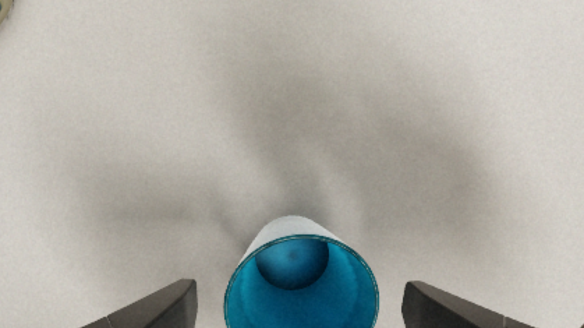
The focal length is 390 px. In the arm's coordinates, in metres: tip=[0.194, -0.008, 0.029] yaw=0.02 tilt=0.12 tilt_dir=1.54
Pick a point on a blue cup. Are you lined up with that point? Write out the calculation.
Blue cup: pixel (294, 261)
Going straight down, the gripper lands at: (293, 258)
Gap right in the picture ≈ 0.000 m
Gap up in the picture ≈ -0.002 m
Picture right, in the arm's axes = (cos(yaw), sin(yaw)) = (cos(0.02), sin(0.02)) = (1.000, 0.020)
Picture up, in the arm's axes = (-sin(yaw), cos(yaw)) = (-0.020, 1.000)
Move = gap right · picture right + gap up · picture up = 0.000 · (1.000, 0.020) + (-0.002) · (-0.020, 1.000) = (0.000, -0.002) m
New position = tip + move = (0.194, -0.008) + (0.000, -0.002) = (0.194, -0.010) m
Distance to move = √(0.000² + (-0.002)²) = 0.002 m
Lined up (within 0.02 m)? 0.002 < 0.02, so yes
